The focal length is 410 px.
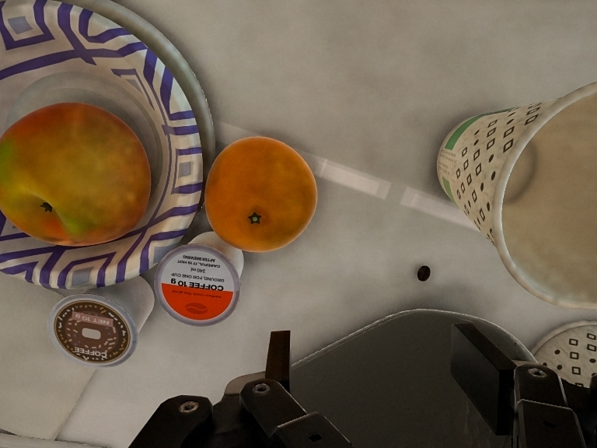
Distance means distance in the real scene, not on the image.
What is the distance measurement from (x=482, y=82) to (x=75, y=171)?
23.0 cm

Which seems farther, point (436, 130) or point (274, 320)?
point (274, 320)

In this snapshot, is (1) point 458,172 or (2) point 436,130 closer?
(1) point 458,172

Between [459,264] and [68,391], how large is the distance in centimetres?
29.1

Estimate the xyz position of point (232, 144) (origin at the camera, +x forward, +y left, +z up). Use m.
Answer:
(0.226, 0.035, 0.043)

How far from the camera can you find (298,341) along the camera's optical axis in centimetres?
29.3

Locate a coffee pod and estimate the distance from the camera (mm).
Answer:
(98, 324), 237 mm

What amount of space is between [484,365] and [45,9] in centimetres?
24.5

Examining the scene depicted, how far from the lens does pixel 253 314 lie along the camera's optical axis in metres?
0.288

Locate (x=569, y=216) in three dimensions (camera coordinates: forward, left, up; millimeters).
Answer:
(213, -145, 4)

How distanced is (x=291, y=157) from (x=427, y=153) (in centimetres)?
9.3

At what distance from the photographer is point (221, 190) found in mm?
212

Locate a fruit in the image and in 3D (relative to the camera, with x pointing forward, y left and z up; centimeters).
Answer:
[95,166], at (20.2, 9.7, 2.7)

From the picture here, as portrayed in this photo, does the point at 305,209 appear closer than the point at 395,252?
Yes

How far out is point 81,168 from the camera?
199 millimetres

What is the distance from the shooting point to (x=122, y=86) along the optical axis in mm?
244

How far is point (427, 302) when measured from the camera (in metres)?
0.285

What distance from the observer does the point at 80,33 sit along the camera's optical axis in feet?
0.681

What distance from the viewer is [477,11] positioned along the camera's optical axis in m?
0.234
